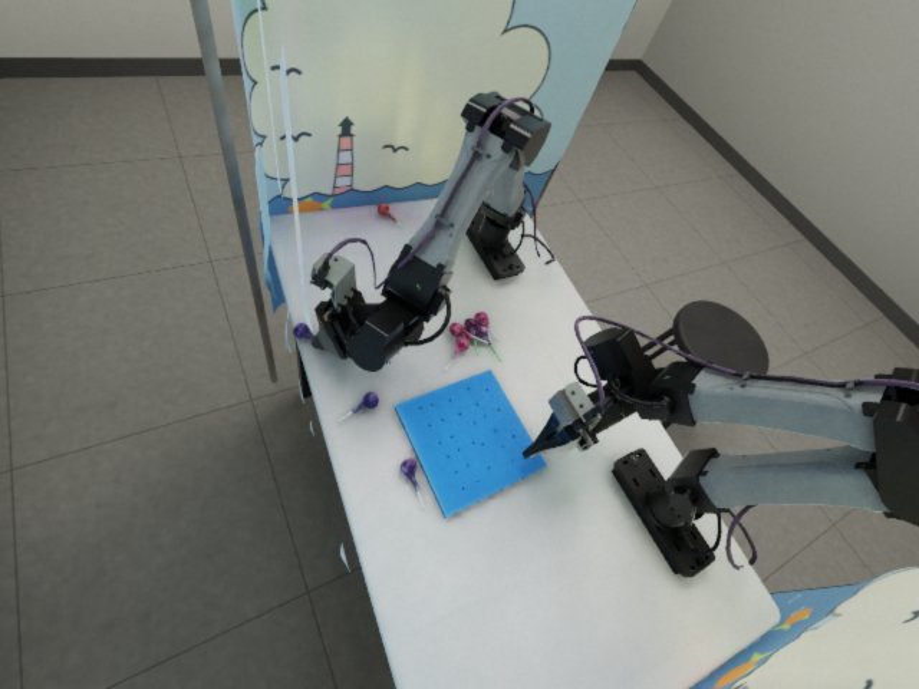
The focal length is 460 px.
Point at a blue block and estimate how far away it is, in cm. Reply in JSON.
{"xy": [468, 464], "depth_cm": 73.5}
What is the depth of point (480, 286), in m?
0.960
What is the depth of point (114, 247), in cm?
164.2
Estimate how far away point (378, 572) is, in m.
0.633
